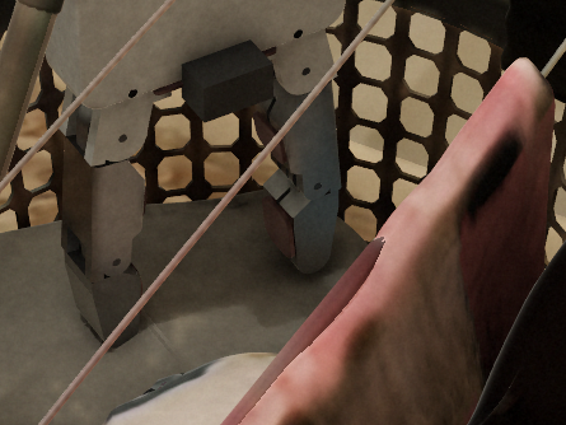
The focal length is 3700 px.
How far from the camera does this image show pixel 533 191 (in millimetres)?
1245

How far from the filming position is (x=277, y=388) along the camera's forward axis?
1.13 meters

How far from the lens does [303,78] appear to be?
191.8cm

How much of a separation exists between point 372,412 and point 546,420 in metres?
0.07

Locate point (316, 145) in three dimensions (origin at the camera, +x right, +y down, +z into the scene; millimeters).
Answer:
(17, -35, 1952)

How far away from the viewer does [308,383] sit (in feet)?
3.74

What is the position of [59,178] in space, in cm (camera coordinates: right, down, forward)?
(-12.4, -1.9, 205.2)

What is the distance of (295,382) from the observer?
1137mm

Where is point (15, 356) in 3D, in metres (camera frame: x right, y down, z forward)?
(-0.143, 0.077, 1.971)

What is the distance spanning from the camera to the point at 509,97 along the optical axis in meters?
1.22

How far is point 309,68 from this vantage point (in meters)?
1.92

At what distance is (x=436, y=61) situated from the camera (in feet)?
6.59

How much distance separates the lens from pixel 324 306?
1152 millimetres
